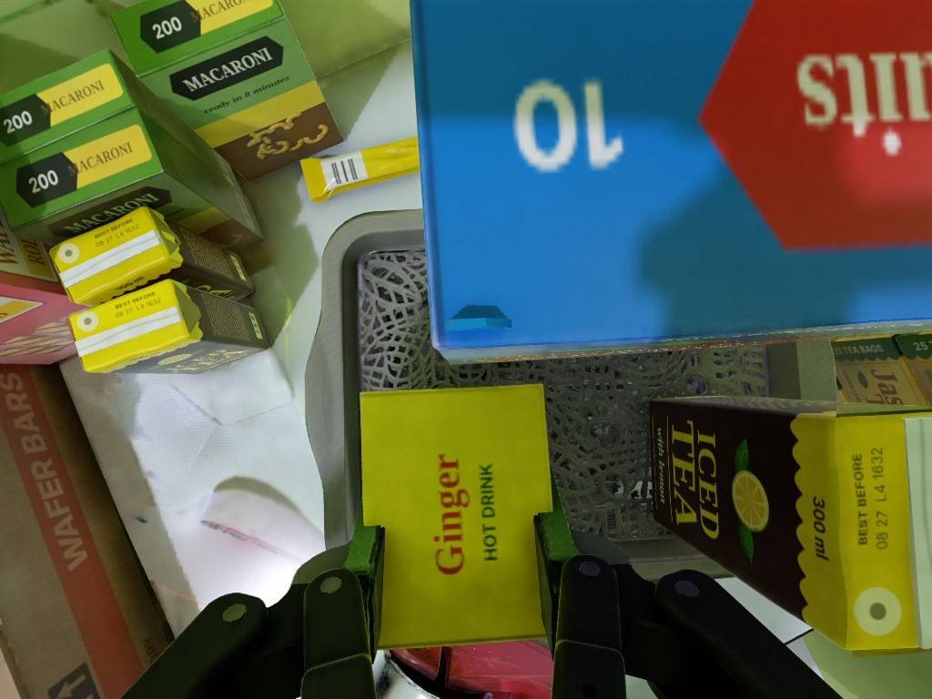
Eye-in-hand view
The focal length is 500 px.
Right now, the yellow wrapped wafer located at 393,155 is 327 mm from the gripper tips.
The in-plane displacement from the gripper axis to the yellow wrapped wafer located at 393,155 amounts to 47 mm left and 105 mm up.
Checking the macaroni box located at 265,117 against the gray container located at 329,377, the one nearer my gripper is the gray container.
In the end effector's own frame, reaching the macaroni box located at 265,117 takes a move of 131 mm left, 129 mm up and 262 mm forward.
